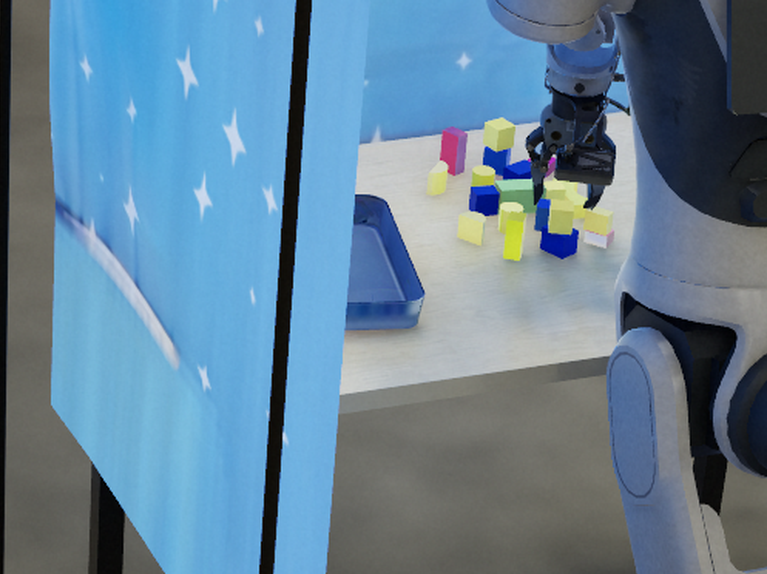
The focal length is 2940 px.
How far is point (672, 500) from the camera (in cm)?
311.8
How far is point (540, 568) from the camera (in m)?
4.287
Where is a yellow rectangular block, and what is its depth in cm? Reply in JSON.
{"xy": [516, 244], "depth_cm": 351.6}
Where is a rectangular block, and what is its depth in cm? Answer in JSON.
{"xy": [452, 144], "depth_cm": 369.4}
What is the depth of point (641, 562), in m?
3.193
